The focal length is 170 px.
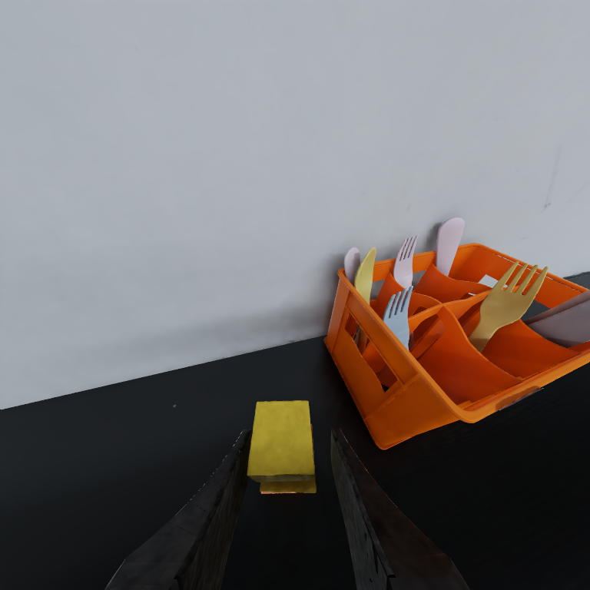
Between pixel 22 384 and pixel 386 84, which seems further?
pixel 22 384

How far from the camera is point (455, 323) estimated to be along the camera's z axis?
0.138 m

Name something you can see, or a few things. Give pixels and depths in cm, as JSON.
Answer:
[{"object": "yellow fork", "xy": [492, 313], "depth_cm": 15.8}, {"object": "light blue fork", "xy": [393, 322], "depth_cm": 13.6}, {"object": "yellow cube", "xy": [285, 429], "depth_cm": 10.2}, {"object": "pale pink knife", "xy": [444, 262], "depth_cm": 20.1}]

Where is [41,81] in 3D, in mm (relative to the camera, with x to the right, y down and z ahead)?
(-107, -90, 73)

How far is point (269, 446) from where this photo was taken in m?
0.096

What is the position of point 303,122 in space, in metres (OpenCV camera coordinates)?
(0.005, -0.105, 0.105)

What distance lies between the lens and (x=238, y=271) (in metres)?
0.161

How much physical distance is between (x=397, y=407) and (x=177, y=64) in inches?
9.28

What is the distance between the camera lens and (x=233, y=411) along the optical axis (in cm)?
19.6

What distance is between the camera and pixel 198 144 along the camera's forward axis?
9.9cm

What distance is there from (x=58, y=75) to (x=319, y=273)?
0.186 metres

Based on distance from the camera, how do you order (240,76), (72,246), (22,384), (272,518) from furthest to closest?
(22,384) > (272,518) > (72,246) > (240,76)

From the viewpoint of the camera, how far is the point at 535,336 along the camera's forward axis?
0.463 feet

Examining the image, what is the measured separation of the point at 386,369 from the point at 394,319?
0.412ft

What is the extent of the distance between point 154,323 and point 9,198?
11.4cm

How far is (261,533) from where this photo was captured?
0.447 feet

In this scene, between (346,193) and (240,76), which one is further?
(346,193)

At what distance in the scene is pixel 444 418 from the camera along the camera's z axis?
0.315 ft
